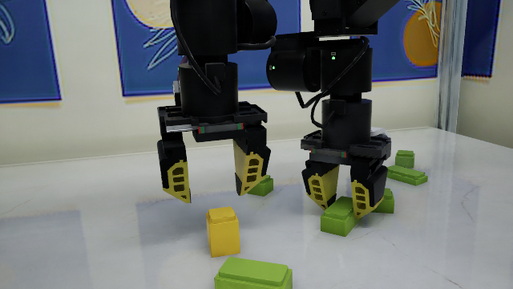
Along its longest axis, the orange toy brick seen at [224, 238] measures 51 millimetres.
The depth of the long green toy brick seen at [337, 218] is 438 millimetres.
Measured from the camera, the orange toy brick seen at [224, 238] is 400 millimetres away.
The real-world width of the orange toy brick seen at [224, 238] is close to 33 millimetres.
